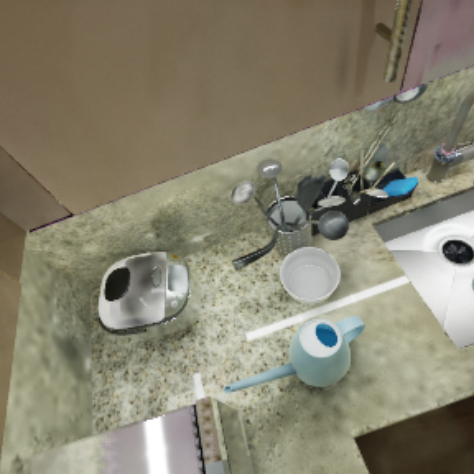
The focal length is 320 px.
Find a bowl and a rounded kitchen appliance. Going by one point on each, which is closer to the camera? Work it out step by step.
Bowl: at (302, 269), depth ~ 91.7 cm
Rounded kitchen appliance: at (144, 305), depth ~ 74.7 cm
Depths: 74.7 < 91.7
Answer: rounded kitchen appliance
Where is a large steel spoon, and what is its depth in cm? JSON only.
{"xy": [265, 171], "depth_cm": 76.2}
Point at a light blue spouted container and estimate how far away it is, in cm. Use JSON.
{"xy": [316, 359], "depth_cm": 63.2}
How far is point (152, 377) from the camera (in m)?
0.847
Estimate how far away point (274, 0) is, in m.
0.271
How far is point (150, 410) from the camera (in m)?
0.804
